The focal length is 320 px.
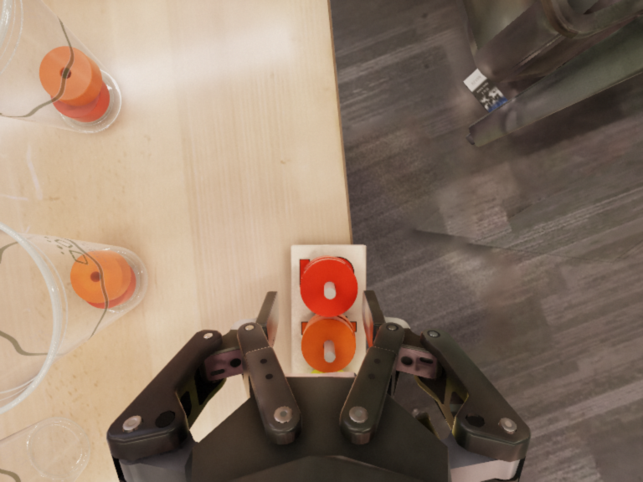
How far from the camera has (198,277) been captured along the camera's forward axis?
0.803 ft

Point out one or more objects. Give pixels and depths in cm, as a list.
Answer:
- red disc [314, 304]: 20.1 cm

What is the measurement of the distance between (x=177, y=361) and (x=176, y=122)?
186mm

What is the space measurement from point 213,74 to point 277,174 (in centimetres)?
9.0

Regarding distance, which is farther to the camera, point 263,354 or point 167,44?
point 167,44

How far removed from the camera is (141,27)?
240 millimetres

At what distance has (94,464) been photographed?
0.250 metres

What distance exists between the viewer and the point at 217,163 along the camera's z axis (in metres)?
0.242

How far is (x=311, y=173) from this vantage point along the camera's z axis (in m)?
0.242

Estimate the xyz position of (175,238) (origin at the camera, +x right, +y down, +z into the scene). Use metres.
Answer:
(-0.112, -0.002, 0.244)

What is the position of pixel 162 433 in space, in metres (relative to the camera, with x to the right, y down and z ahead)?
(-0.051, 0.061, 0.101)

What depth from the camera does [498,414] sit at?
0.108 meters

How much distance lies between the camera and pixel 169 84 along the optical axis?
0.241 meters

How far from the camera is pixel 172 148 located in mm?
242

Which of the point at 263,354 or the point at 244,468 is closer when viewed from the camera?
the point at 244,468

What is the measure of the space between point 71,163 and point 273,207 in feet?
0.520

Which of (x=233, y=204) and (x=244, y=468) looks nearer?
(x=244, y=468)

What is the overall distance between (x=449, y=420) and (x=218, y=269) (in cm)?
18.1
